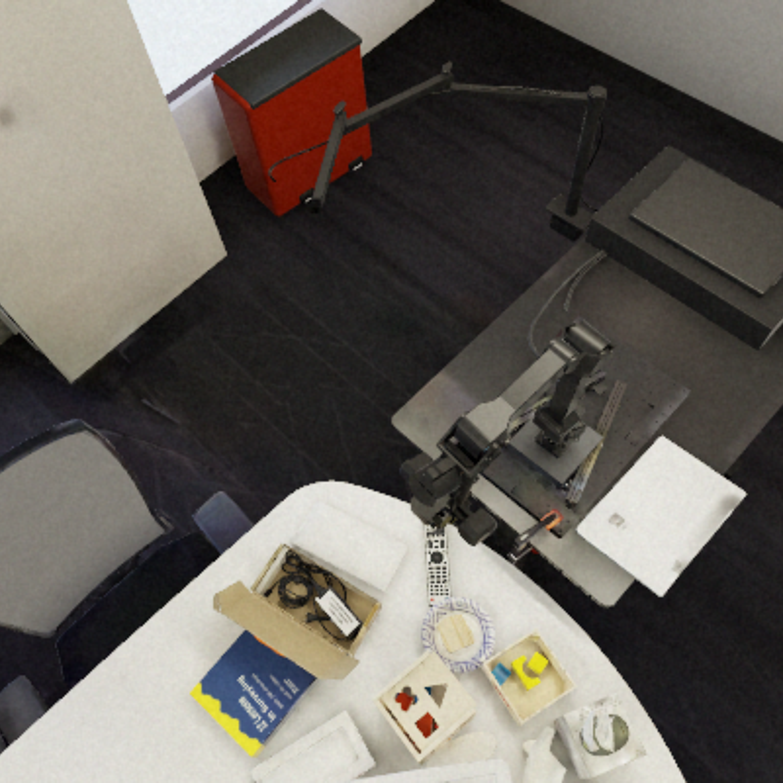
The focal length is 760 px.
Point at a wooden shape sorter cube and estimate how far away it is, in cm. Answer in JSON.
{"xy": [425, 670], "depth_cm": 145.0}
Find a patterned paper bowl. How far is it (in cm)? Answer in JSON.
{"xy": [431, 619], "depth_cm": 158.8}
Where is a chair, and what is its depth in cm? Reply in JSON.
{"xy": [96, 529], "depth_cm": 178.4}
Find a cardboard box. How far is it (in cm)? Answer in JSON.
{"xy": [267, 623], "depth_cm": 154.9}
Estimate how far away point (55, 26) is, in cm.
199.2
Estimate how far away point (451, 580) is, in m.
1.655
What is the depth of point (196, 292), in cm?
301.1
